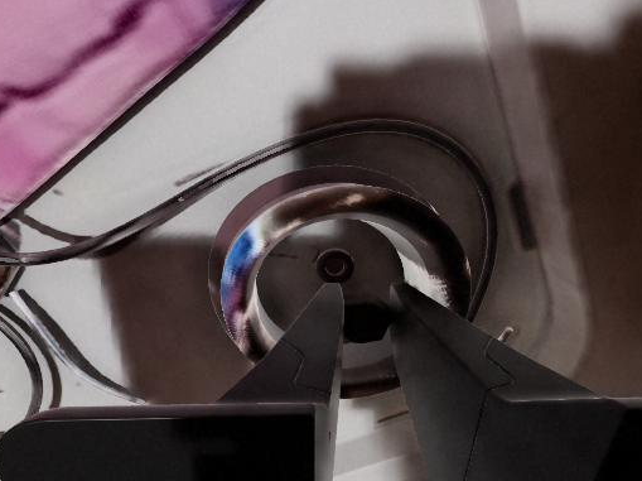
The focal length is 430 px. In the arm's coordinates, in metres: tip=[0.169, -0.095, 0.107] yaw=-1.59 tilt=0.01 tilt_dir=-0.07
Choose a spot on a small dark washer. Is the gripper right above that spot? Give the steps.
Small dark washer: pixel (342, 254)
Spot straight below the gripper: (352, 267)
Offset right in the picture ~ -0.003 m
Offset up in the picture ~ 0.005 m
Picture right, in the arm's axes = (cos(yaw), sin(yaw)) = (cos(-1.59), sin(-1.59)) = (-0.019, -1.000)
Picture up, in the arm's axes = (-sin(yaw), cos(yaw)) = (1.000, -0.019)
Move = offset right * picture right + offset up * picture up = -0.003 * (-0.019, -1.000) + 0.005 * (1.000, -0.019) = (0.005, 0.003) m
Target = tip + move = (0.169, -0.095) + (0.005, 0.003) = (0.174, -0.092) m
Length of the move = sqrt(0.005**2 + 0.003**2) = 0.006 m
Lined up (within 0.02 m)? 0.006 < 0.02, so yes
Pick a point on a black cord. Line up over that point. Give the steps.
Black cord: pixel (380, 126)
Spot straight below the gripper: (352, 267)
Offset right in the picture ~ 0.005 m
Offset up in the picture ~ 0.041 m
Picture right, in the arm's axes = (cos(yaw), sin(yaw)) = (cos(-1.59), sin(-1.59)) = (-0.019, -1.000)
Picture up, in the arm's axes = (-sin(yaw), cos(yaw)) = (1.000, -0.019)
Move = offset right * picture right + offset up * picture up = 0.005 * (-0.019, -1.000) + 0.041 * (1.000, -0.019) = (0.041, -0.006) m
Target = tip + move = (0.169, -0.095) + (0.041, -0.006) = (0.210, -0.101) m
Length of the move = sqrt(0.041**2 + (-0.006)**2) = 0.041 m
Lined up already (within 0.02 m)? 0.041 >= 0.02, so no
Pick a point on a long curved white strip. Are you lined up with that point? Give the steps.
Long curved white strip: pixel (38, 330)
Spot straight below the gripper: (352, 267)
Offset right in the picture ~ -0.097 m
Offset up in the picture ~ -0.019 m
Picture right, in the arm's axes = (cos(yaw), sin(yaw)) = (cos(-1.59), sin(-1.59)) = (-0.019, -1.000)
Picture up, in the arm's axes = (-sin(yaw), cos(yaw)) = (1.000, -0.019)
Move = offset right * picture right + offset up * picture up = -0.097 * (-0.019, -1.000) + (-0.019) * (1.000, -0.019) = (-0.017, 0.097) m
Target = tip + move = (0.169, -0.095) + (-0.017, 0.097) = (0.152, 0.002) m
Length of the move = sqrt((-0.017)**2 + 0.097**2) = 0.098 m
Lined up (within 0.02 m)? 0.098 >= 0.02, so no
